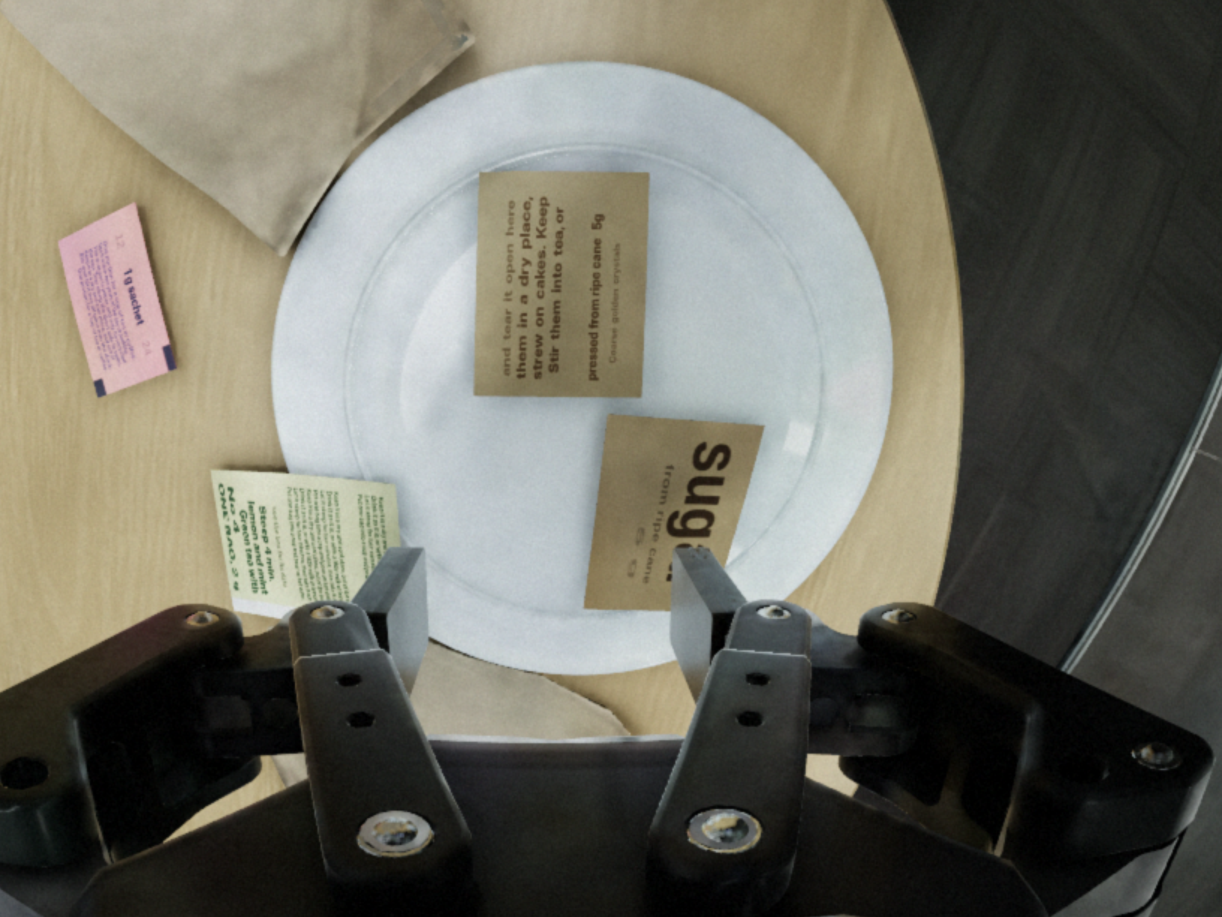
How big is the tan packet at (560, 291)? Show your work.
True size ≈ 6.1 cm
Edges: (558, 397), (564, 170)
Apparent size = √((564 - 558)² + (397 - 170)²) = 227 px
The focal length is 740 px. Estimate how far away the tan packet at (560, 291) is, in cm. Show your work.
Depth = focal length · true size / apparent size = 740 · 6.1 / 227 = 19.9 cm
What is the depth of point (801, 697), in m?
0.069
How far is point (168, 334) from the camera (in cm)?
21.1
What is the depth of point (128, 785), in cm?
7.4
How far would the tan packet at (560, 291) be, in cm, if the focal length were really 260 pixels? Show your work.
Depth = focal length · true size / apparent size = 260 · 6.1 / 227 = 7.0 cm
